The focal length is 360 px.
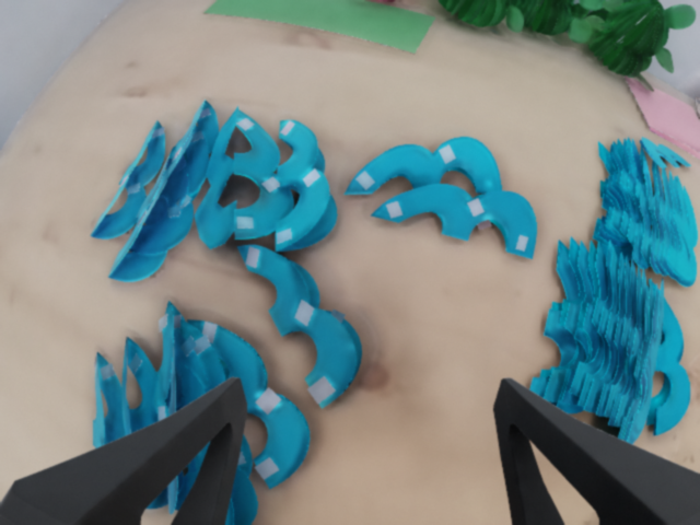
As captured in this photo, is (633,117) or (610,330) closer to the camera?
(610,330)

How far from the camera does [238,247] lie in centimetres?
19.2

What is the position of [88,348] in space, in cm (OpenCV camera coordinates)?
(-15.7, 5.1, 17.4)

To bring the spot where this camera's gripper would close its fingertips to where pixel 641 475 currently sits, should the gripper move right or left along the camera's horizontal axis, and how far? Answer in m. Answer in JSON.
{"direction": "right", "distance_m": 0.045}

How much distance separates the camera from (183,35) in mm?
274

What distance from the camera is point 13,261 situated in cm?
19.3

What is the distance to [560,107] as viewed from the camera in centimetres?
24.0

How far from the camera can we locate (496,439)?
15.9 cm

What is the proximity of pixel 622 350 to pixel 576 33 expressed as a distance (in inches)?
11.29

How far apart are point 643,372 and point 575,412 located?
0.048 m

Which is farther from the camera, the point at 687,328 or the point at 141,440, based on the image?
the point at 687,328

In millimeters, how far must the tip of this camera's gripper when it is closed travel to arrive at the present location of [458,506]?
102

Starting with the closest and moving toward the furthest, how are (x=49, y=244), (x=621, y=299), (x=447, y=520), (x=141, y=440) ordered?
1. (x=141, y=440)
2. (x=447, y=520)
3. (x=621, y=299)
4. (x=49, y=244)

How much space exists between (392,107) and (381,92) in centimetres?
1.7

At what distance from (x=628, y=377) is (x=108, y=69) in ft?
1.577

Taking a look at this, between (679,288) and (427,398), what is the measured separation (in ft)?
0.683

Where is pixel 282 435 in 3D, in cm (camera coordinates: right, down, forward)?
(-3.2, 8.2, 15.6)

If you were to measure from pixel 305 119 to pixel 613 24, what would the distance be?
301 millimetres

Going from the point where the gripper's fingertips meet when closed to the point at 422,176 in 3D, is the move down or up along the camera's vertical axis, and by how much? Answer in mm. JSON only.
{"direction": "up", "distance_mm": 91}

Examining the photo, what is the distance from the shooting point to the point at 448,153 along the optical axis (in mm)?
200

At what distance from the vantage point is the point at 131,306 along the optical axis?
18.3 cm

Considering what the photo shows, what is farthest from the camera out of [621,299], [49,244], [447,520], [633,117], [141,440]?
[633,117]

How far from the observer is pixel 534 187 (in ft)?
0.693

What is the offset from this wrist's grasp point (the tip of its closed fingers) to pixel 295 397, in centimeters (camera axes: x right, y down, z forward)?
(-3.3, 2.5, 6.2)

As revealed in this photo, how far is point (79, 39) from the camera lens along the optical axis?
299mm

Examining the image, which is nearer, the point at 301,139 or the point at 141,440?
the point at 141,440

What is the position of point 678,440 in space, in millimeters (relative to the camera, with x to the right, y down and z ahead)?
(218, 118, 149)
